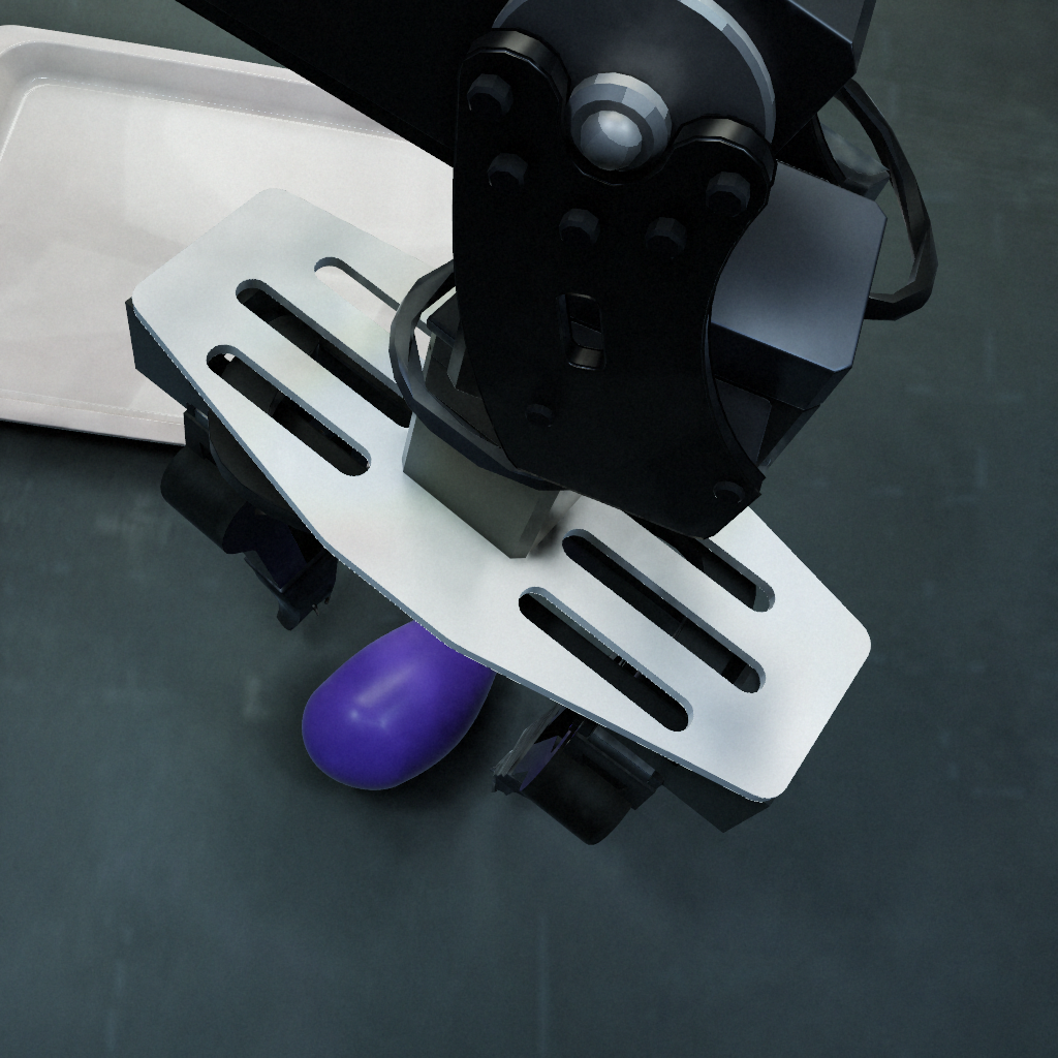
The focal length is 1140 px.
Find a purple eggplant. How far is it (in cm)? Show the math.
Pixel: (382, 723)
Edge pixels: (348, 660), (444, 756)
Size in the image = sqrt((444 - 348)^2 + (756 - 660)^2) = 136 px
Real size: about 3.5 cm
Depth = focal length * real size / size in the image = 1140 * 3.5 / 136 = 29.3 cm
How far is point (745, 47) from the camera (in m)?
0.091
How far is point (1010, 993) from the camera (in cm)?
31.8
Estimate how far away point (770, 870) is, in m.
0.320
